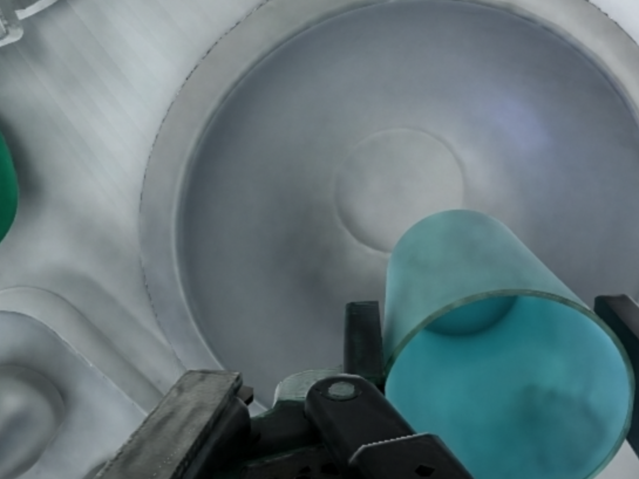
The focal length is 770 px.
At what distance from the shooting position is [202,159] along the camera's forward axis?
0.237 meters

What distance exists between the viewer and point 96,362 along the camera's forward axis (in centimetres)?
23.3

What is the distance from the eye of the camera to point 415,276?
16.6 centimetres

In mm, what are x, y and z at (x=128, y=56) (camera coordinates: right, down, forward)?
(-53, -51, 217)

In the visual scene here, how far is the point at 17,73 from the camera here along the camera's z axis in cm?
21.9

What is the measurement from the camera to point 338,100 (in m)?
0.272

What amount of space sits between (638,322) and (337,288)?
157 millimetres

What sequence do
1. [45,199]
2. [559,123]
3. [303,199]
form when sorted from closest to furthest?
[45,199] < [559,123] < [303,199]

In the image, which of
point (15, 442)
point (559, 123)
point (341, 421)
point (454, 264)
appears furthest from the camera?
point (559, 123)

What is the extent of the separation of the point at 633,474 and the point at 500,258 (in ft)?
0.473

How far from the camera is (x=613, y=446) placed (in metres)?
0.148

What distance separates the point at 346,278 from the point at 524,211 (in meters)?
0.071

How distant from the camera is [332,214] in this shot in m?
0.294

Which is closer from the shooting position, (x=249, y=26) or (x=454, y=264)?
(x=454, y=264)

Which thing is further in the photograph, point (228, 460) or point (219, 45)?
point (219, 45)

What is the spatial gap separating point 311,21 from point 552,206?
11.6 cm

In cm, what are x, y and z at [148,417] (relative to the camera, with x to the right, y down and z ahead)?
(-2.4, 2.5, 10.9)

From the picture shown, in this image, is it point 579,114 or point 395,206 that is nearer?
point 579,114

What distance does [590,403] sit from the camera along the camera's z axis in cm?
16.0

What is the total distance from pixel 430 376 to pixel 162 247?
9.0 centimetres

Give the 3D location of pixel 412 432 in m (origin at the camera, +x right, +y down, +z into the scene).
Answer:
(0.013, 0.027, 0.109)

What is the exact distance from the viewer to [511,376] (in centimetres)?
18.9
